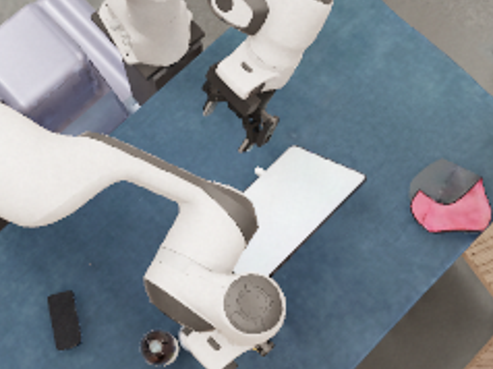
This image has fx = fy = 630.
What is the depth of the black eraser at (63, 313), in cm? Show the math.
Actual size ≈ 11.3 cm
Edges: (60, 292), (70, 348)
Size in the image = √((70 - 60)² + (348 - 292)²) = 57 px
Distance = focal length × actual size / size in the image = 630 × 11.3 / 57 = 124.9 cm
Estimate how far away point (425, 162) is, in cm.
135.2
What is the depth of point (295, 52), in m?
0.915
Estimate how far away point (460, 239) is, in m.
1.312
